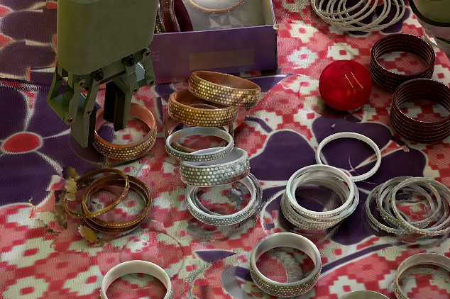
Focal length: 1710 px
Does the red rounded ball at pixel x=351, y=86 have a width larger than 0.072 feet?
Yes
Compute the depth of the red rounded ball at pixel x=351, y=86 in camera coordinates. (Unit: feet)
Roughly 6 feet
